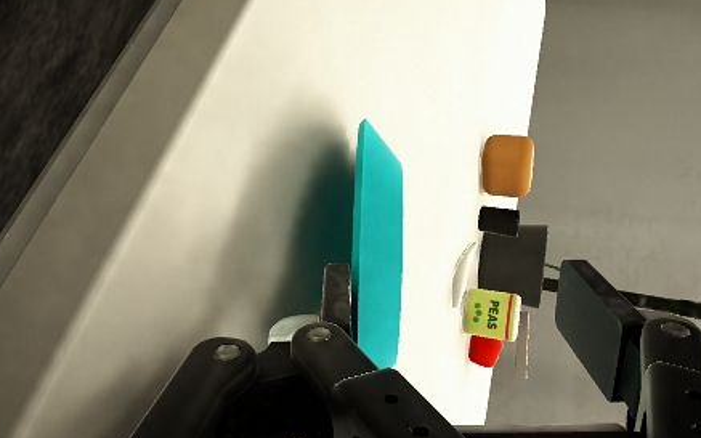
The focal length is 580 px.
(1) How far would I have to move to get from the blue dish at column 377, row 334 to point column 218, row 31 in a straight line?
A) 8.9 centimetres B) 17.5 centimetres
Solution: A)
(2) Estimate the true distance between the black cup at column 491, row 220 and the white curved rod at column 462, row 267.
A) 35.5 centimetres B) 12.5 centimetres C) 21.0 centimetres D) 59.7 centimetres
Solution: B)
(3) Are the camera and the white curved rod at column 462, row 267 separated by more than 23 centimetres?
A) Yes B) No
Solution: A)
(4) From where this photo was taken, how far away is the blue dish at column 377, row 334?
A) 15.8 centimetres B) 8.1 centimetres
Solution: A)
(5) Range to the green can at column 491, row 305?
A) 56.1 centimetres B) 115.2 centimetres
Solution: A)
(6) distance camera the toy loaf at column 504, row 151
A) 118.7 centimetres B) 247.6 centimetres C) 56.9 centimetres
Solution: C)
